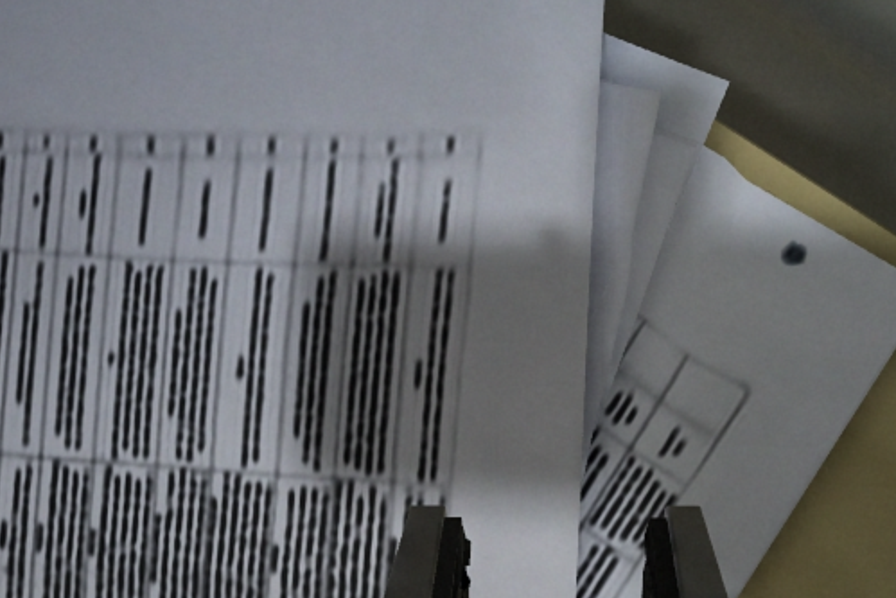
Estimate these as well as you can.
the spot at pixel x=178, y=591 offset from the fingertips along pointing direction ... 11 cm
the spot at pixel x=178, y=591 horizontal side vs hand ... left
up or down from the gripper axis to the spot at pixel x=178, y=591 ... down
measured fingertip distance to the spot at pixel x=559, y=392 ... 14 cm
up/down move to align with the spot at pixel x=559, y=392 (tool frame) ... down 5 cm
